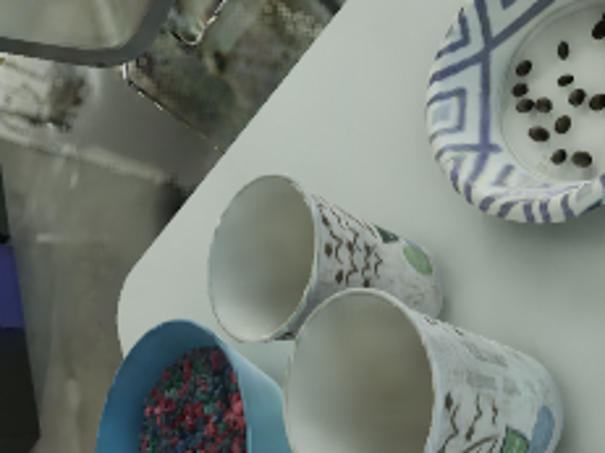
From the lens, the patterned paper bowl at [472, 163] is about 0.426 m away.
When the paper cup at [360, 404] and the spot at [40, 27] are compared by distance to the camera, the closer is the paper cup at [360, 404].
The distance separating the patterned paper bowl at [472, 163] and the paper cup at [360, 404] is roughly 0.140 m.
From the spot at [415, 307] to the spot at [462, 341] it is 0.090 m.
